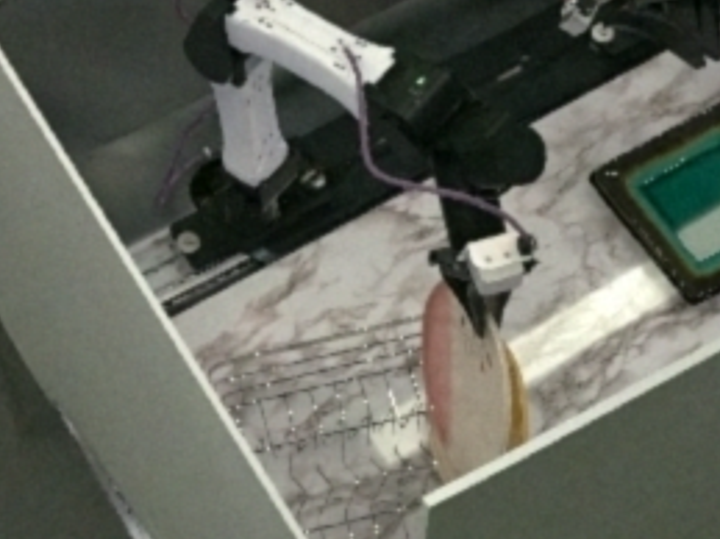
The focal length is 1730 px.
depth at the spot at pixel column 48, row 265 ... 147 cm
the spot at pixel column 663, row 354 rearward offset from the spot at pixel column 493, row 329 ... 34 cm
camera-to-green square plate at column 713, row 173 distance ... 218 cm
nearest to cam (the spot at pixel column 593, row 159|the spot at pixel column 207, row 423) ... the spot at pixel column 207, row 423
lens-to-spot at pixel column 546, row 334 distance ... 209 cm
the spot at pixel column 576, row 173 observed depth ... 220 cm
